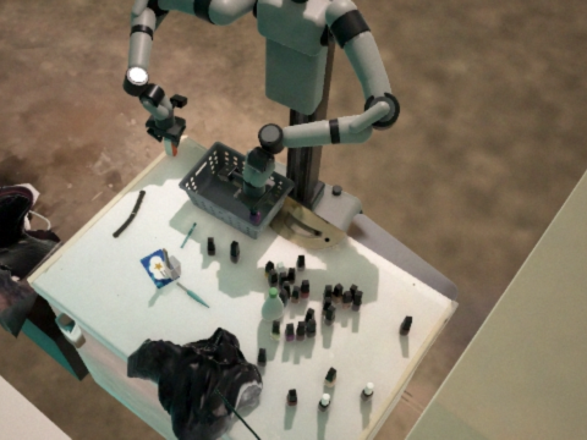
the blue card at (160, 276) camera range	6 ft.
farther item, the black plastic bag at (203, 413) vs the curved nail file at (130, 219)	The curved nail file.
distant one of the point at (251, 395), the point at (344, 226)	The point at (344, 226).
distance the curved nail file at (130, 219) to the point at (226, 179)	1 ft.
